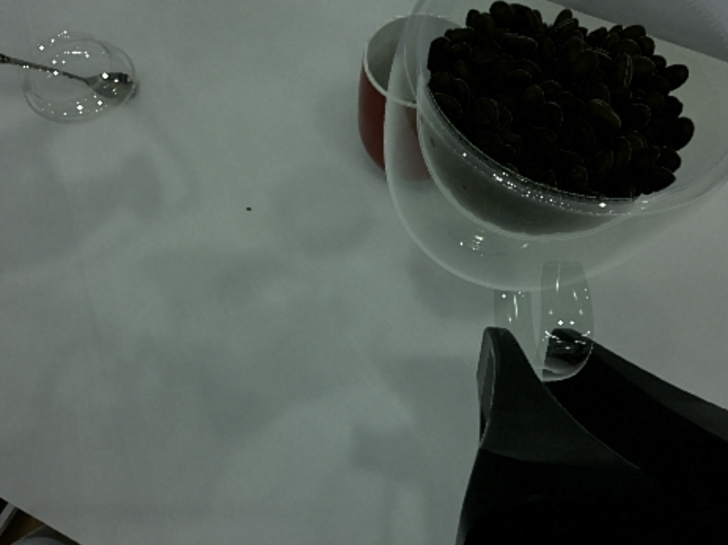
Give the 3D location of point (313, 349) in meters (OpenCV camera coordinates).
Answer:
(-0.034, 0.055, 0.269)

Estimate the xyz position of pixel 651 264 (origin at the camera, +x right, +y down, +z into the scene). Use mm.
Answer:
(233, -6, 272)

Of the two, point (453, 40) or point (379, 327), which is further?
point (379, 327)

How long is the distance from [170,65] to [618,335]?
453 millimetres

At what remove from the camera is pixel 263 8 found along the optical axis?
0.370 m

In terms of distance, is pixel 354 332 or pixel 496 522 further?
pixel 354 332

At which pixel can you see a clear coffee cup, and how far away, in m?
(458, 215), 0.090 m

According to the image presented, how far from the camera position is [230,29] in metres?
0.364

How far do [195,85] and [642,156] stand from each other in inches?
14.54

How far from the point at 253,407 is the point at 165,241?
148 mm

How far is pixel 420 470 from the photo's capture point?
0.242 m

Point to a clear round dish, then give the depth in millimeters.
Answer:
(60,91), 346 millimeters

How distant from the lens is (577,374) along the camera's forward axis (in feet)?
0.303

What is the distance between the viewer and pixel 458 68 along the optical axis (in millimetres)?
97

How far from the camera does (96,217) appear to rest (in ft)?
1.016

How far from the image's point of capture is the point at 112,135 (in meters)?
0.332

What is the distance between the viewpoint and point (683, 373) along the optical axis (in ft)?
0.813

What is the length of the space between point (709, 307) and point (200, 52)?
49.4 centimetres

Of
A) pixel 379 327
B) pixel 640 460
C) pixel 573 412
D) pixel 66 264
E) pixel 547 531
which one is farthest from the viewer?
pixel 66 264
